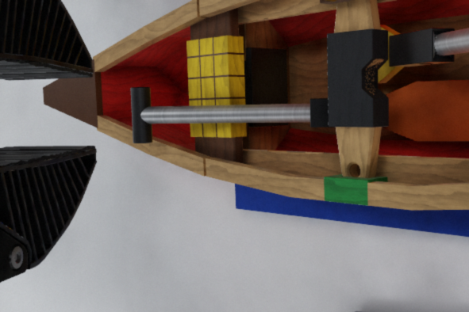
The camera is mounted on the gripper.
Along the approach direction, how far must the gripper still advance to reach the paddle at (x=467, y=113)? Give it in meters. around 0.084 metres
Is the pointing axis of your fingers within 0.041 metres of the yoke at (x=363, y=56)? no
Need the left-right offset of the paddle at (x=467, y=113) wrt the fingertips. Give it in meters. 0.128 metres right
sideways move needed to align with the spot at pixel (x=200, y=42)? Give it in meters. 0.011 metres right
In the tool frame, what's the up/down move from the current aim to the spot at pixel (x=200, y=42)? Give it in meters. 0.032 metres up
